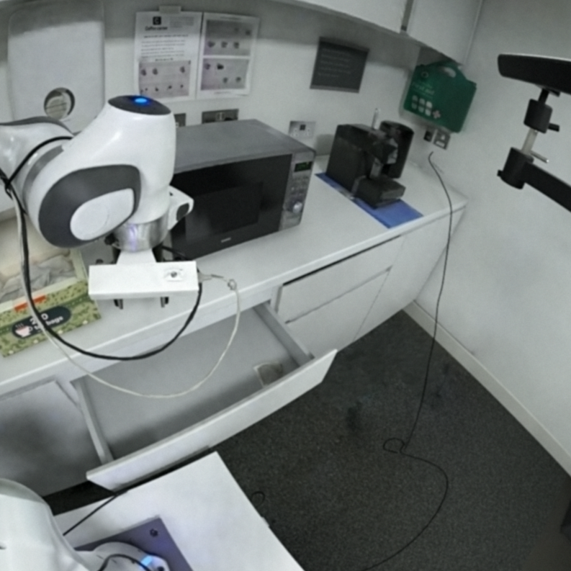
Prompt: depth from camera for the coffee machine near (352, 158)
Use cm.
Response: It's about 109.1 centimetres away.

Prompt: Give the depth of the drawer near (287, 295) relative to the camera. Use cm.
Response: 86.8 centimetres or so.

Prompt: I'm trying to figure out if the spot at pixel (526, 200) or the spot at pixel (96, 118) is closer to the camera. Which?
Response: The spot at pixel (96, 118), by the look of it.

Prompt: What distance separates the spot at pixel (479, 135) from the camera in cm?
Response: That's 122.5 centimetres.

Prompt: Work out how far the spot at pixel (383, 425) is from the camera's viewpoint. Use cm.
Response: Somewhere near 143.4 centimetres.

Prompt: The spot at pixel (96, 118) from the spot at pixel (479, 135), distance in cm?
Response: The distance is about 162.3 centimetres.

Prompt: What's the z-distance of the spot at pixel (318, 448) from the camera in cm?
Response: The spot at pixel (318, 448) sits about 131.7 centimetres away.

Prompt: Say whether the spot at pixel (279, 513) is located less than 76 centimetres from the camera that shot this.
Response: No.

